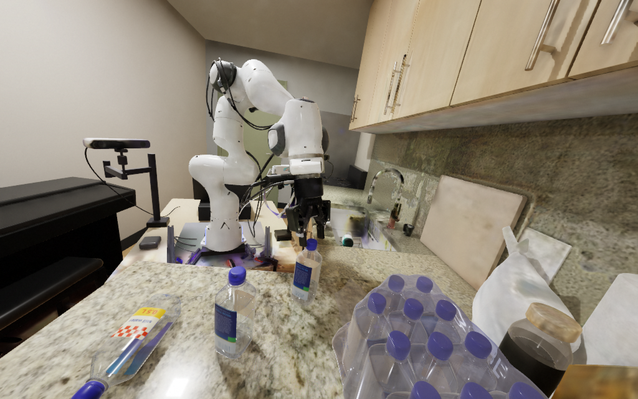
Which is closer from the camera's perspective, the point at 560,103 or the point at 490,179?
the point at 560,103

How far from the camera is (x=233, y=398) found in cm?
32.7

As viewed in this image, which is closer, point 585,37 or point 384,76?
point 585,37

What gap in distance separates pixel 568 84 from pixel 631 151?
271 millimetres

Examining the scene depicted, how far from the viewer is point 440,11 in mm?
691

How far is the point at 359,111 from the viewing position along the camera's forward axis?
1.623 meters

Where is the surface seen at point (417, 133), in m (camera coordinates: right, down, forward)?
(0.631, -0.422, 1.260)

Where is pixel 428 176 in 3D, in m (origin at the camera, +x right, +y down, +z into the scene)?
(0.612, -0.130, 1.092)

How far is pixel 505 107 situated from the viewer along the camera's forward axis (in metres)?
0.523

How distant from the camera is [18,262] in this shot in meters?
1.141

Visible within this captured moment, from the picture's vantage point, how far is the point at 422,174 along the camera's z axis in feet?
3.771

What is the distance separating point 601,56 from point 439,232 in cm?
75.3

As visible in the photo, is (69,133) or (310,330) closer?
(310,330)

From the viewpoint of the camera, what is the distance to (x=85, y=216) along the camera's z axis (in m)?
1.127

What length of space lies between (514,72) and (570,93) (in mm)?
103

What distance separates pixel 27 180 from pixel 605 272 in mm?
2531

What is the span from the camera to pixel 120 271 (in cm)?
70.8
